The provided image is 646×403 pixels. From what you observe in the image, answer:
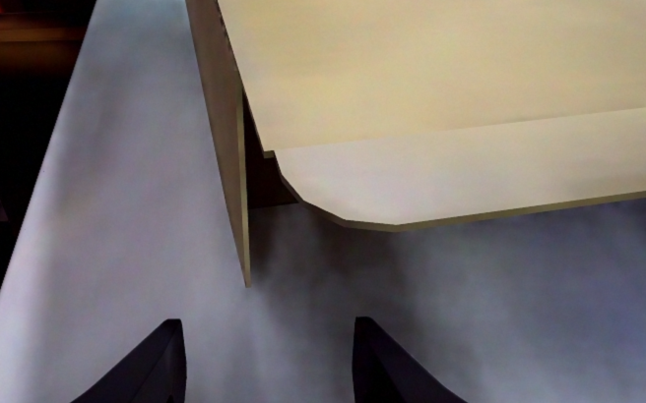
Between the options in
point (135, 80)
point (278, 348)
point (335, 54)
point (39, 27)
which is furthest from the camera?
point (39, 27)

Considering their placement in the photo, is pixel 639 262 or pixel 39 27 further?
pixel 39 27

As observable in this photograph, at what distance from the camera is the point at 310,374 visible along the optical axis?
162 millimetres

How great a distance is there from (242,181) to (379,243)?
0.074m

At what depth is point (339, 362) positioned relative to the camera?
16.6 cm

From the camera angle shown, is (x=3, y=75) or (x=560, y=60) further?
(x=3, y=75)

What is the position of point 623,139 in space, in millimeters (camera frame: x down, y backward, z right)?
(-11, -106, 52)

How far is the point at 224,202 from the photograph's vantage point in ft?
0.712

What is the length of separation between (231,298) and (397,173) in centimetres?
10.2

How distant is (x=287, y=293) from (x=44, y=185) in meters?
0.110

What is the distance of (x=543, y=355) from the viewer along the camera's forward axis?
0.173 m

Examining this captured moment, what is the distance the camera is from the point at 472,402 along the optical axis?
15.9 centimetres

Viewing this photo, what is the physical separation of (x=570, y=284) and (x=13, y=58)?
3.079 feet

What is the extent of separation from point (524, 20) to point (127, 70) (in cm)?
21.3

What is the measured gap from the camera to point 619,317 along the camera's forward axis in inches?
7.31

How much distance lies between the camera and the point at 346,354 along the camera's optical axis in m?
0.168

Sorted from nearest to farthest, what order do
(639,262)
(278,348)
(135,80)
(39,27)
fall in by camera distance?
1. (278,348)
2. (639,262)
3. (135,80)
4. (39,27)

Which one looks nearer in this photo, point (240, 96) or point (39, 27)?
point (240, 96)

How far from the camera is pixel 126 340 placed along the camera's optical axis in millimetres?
167

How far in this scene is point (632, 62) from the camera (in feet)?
0.421

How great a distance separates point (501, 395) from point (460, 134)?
9.0cm

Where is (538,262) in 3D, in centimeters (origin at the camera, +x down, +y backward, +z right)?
(2.1, -20.2, 7.2)

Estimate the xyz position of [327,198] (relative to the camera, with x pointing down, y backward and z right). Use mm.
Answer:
(0, -89, 1)
